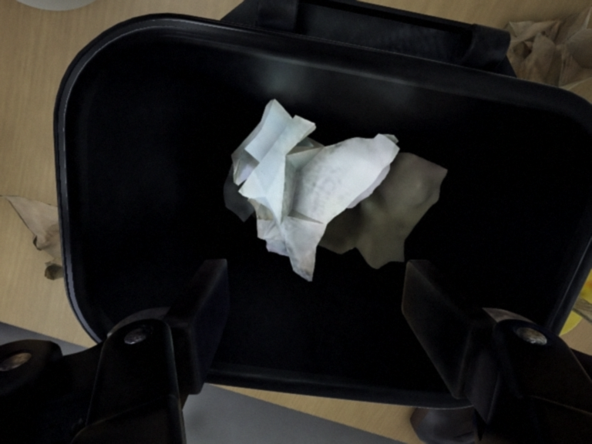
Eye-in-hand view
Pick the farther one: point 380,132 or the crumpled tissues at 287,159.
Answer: My answer is point 380,132.
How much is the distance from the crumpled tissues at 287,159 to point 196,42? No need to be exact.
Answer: Roughly 6 cm in a straight line.
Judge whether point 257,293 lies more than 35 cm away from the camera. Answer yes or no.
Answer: No.
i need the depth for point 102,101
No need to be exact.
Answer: About 9 cm from the camera.
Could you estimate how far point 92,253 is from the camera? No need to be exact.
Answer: Roughly 10 cm from the viewpoint.
